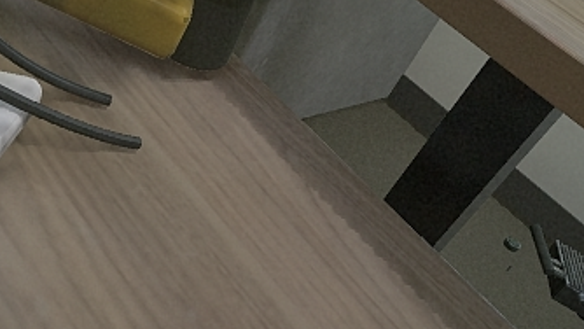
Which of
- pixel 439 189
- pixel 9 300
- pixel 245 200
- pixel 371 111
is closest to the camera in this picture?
pixel 9 300

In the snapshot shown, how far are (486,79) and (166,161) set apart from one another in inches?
38.14

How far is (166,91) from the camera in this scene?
34.9 cm

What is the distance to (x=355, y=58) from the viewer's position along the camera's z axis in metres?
1.824

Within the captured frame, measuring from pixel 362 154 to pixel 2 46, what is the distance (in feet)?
5.468

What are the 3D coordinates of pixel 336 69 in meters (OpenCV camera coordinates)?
(0.123, -0.267, 1.788)

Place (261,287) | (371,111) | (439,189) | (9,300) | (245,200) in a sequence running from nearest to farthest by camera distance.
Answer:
(9,300) < (261,287) < (245,200) < (439,189) < (371,111)

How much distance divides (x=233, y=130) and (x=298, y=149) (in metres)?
0.040

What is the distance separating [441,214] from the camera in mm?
1293

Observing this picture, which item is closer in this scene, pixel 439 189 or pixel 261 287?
pixel 261 287

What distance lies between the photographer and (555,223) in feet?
6.406

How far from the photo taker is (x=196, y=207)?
11.55 inches

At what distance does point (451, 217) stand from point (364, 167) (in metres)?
0.602

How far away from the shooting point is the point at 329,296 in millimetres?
290

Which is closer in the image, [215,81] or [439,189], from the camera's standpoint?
[215,81]

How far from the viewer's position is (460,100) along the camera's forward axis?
1212 millimetres

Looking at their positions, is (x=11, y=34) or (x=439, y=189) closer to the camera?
(x=11, y=34)

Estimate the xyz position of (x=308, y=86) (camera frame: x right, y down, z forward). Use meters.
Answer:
(0.044, -0.213, 1.747)

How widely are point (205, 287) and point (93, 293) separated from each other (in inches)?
1.83

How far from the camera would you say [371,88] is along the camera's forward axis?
2053mm

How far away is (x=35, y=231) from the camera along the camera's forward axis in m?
0.243

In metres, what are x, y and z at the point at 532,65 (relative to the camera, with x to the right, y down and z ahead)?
(0.115, -0.048, 0.316)

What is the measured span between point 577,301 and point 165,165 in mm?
1021
